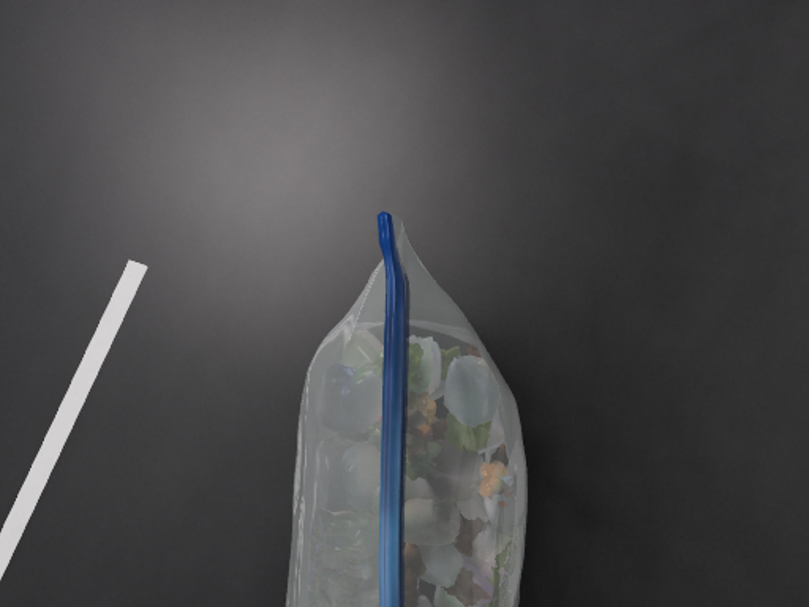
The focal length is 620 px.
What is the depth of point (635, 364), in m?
0.274
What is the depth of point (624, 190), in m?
0.278
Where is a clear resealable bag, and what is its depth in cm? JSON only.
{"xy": [421, 549], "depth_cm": 14.2}
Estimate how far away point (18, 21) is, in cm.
28.0
